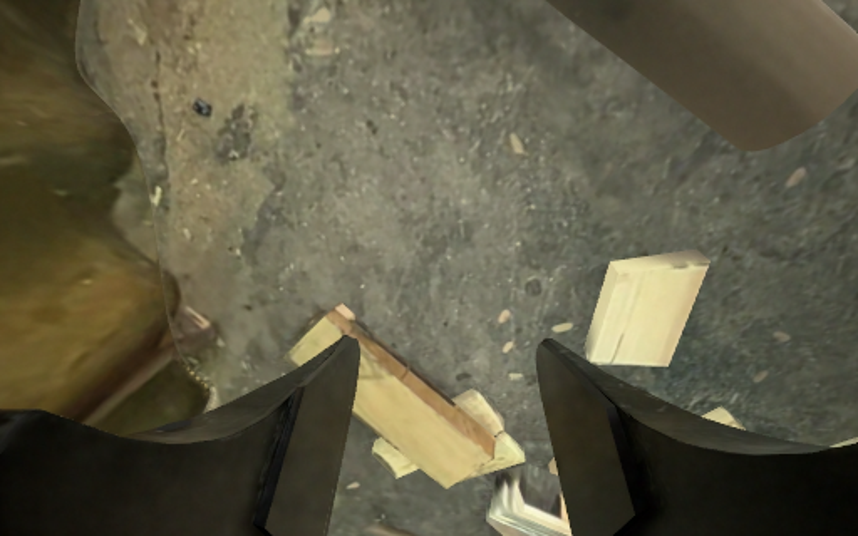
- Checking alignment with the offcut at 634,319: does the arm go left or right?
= right
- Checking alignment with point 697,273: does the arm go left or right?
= right
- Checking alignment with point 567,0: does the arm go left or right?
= right
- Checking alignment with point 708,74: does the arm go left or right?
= right
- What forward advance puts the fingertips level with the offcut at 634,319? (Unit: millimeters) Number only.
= 23
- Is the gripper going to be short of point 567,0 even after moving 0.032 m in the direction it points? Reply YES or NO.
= YES
